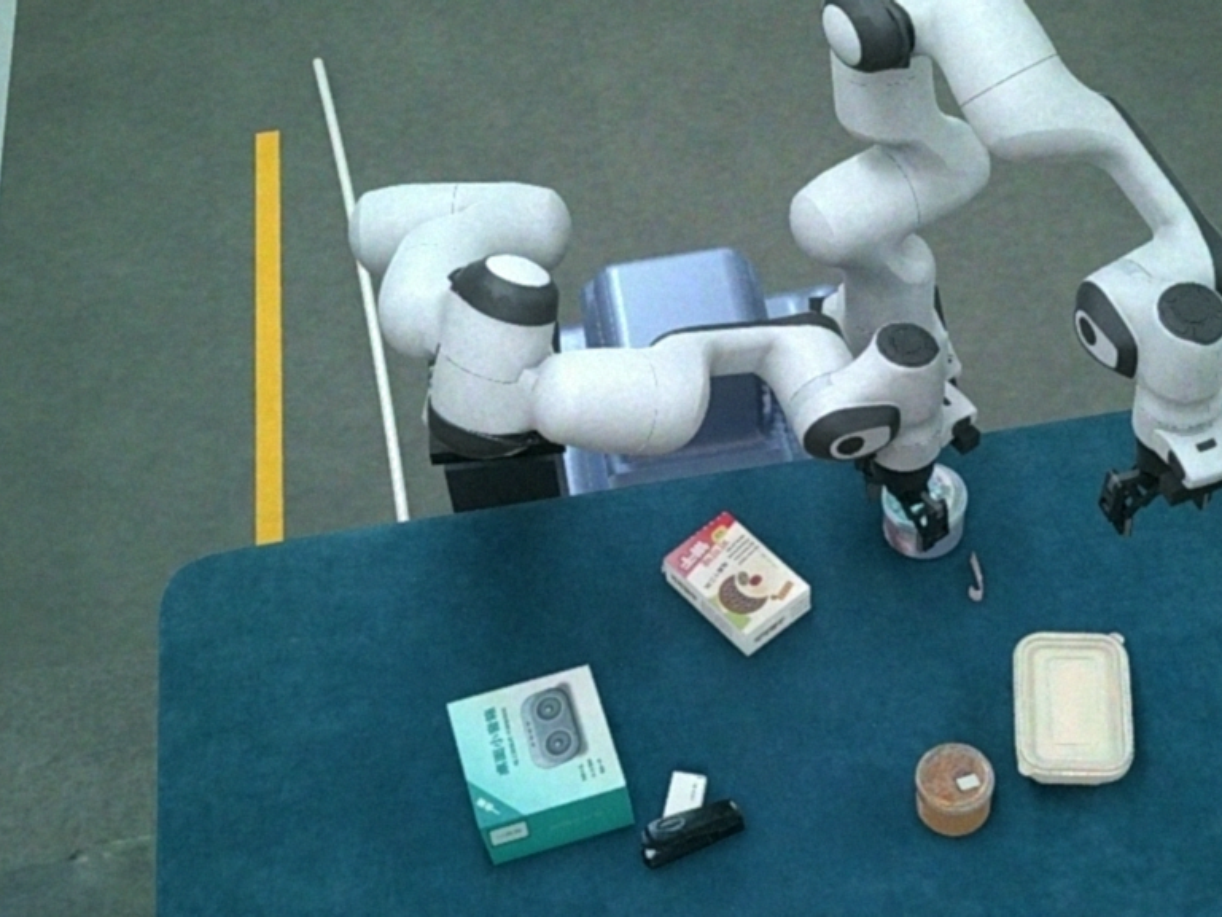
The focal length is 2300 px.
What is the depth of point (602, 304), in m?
3.02
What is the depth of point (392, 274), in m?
2.42
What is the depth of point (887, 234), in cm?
262.8
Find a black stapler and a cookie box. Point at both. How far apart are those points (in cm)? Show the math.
Black stapler: pixel (683, 835), depth: about 250.1 cm
Cookie box: pixel (732, 597), depth: about 269.8 cm
Offset across the image: about 25.2 cm
Depth offset = 269.8 - 250.1 = 19.7 cm
Straight-line distance = sqrt(offset across the image^2 + depth offset^2) = sqrt(25.2^2 + 19.7^2) = 32.0 cm
